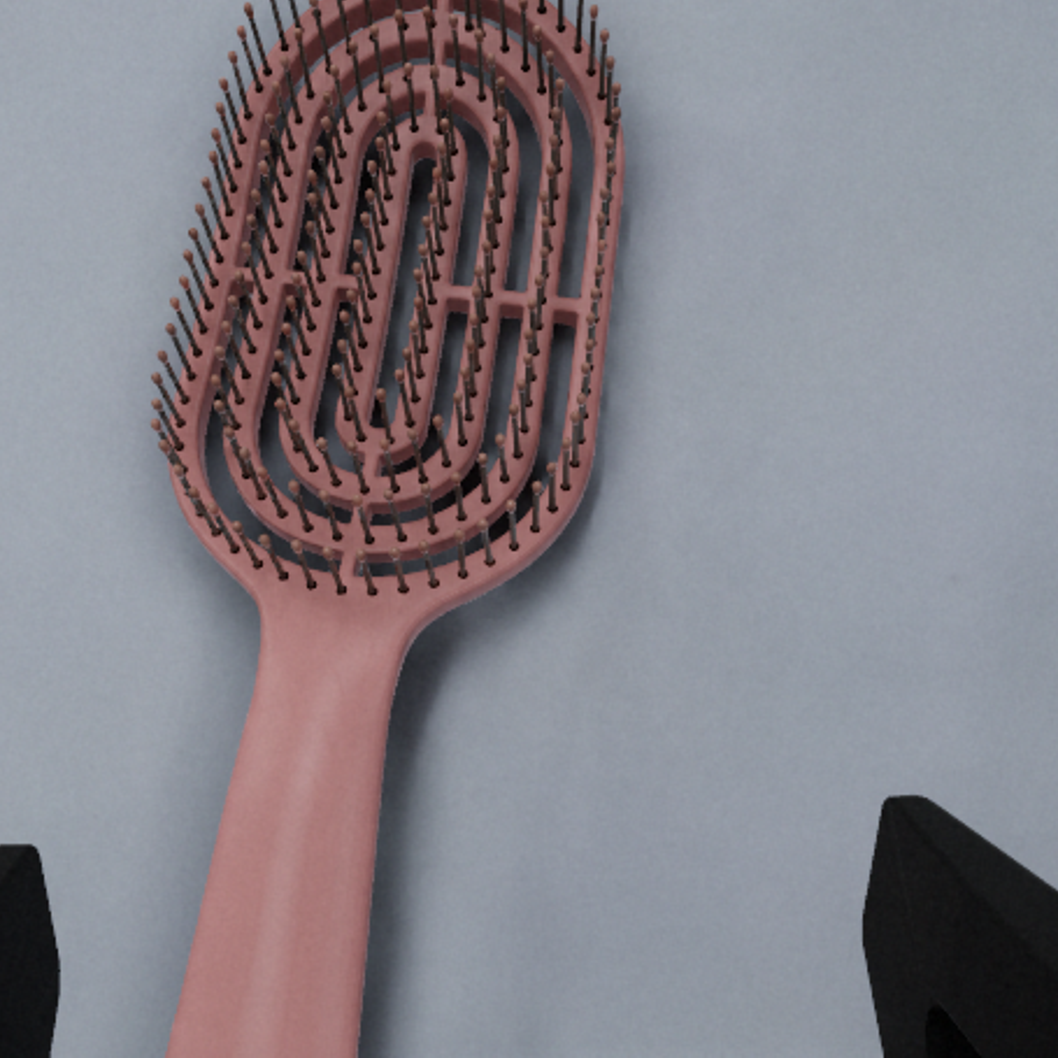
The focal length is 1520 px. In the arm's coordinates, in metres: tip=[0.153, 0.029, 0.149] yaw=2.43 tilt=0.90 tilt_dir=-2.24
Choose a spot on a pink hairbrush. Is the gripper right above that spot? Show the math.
Pink hairbrush: pixel (254, 908)
Spot straight below the gripper: (503, 993)
Gap right in the image ≈ -0.033 m
Gap up in the image ≈ 0.010 m
Image right, in the arm's axes = (cos(yaw), sin(yaw)) = (cos(2.43), sin(2.43)) = (-0.757, 0.653)
Image up, in the arm's axes = (-sin(yaw), cos(yaw)) = (-0.653, -0.757)
Move = gap right * image right + gap up * image up = -0.033 * (-0.757, 0.653) + 0.010 * (-0.653, -0.757) = (0.018, -0.029) m
Target = tip + move = (0.153, 0.029) + (0.018, -0.029) = (0.171, 0.000) m
Length of the move = sqrt(0.018^2 + (-0.029)^2) = 0.034 m
Lined up (within 0.02 m)? 0.034 >= 0.02, so no
